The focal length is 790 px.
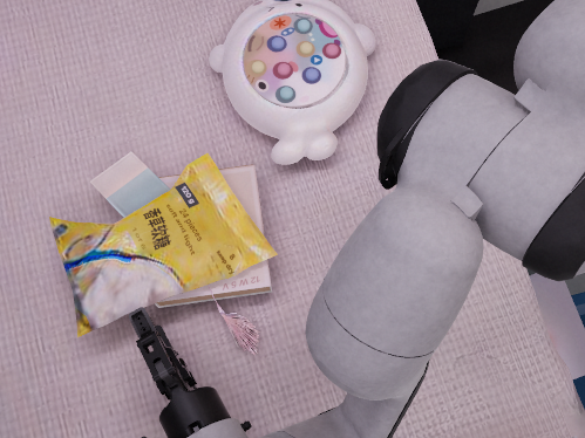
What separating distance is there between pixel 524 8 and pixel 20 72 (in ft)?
3.790

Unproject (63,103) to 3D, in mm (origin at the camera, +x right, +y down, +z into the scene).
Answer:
(-328, -166, 1135)

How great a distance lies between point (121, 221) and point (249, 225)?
0.164 meters

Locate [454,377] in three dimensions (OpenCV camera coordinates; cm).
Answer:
(20.9, 20.6, 101.6)

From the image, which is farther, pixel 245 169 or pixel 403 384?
pixel 245 169

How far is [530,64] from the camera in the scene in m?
0.611

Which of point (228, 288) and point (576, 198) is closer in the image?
point (576, 198)

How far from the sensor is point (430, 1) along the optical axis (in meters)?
1.565

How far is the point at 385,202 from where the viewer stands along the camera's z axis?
0.606 metres

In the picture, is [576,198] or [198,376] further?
[198,376]

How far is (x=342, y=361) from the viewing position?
2.072 ft

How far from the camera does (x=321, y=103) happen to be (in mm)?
1073

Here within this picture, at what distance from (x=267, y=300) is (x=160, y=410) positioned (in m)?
0.200

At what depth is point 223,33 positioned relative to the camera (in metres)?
1.163

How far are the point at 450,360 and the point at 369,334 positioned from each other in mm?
450

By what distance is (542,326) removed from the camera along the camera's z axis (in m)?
1.034

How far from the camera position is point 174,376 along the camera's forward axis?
0.895 meters
